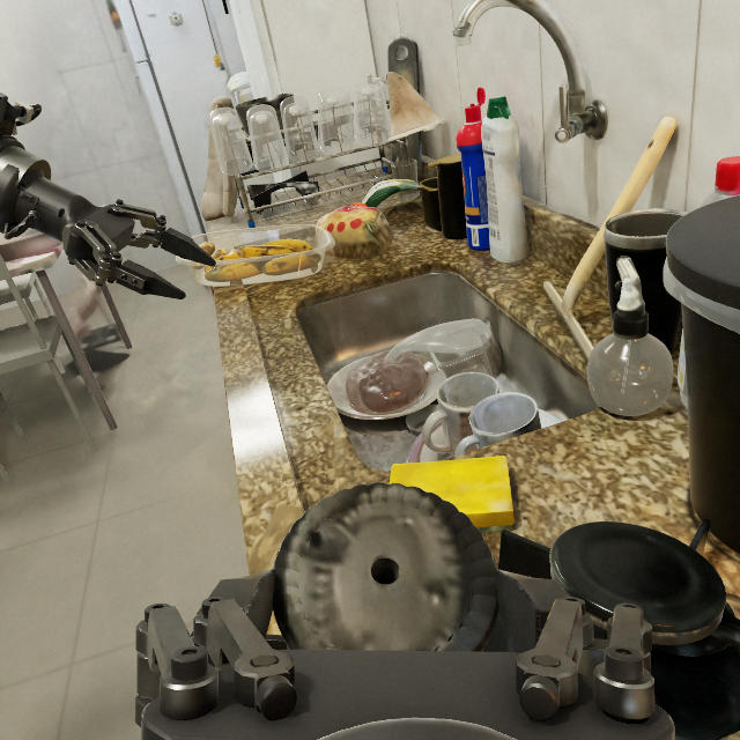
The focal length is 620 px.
Query: Need to know if the black burner cap at 665,587 is further from the camera than the point at 288,10.
Result: no
Query: Compute the depth of the point at 652,49 in camera coordinates. Measure in mm. Reply in plain English.
Result: The camera is 714 millimeters from the point at 652,49.
Query: Tell me how far it is between the drinking glass at 227,121 and the clear spray bottle at 627,362. Measure in mm. Reply in plain English.
Result: ~1010 millimeters
Query: What's the camera's distance to the drinking glass at 227,121? Measure in mm. Reply in plain English.
Result: About 1300 millimeters from the camera.
Query: Which is nearest the camera out of the point at 698,493 and the clear spray bottle at 627,362? Reply in plain English.
Result: Should be the point at 698,493.
Query: Under 600 millimeters from the camera, the white bottle at 503,192?
Result: no
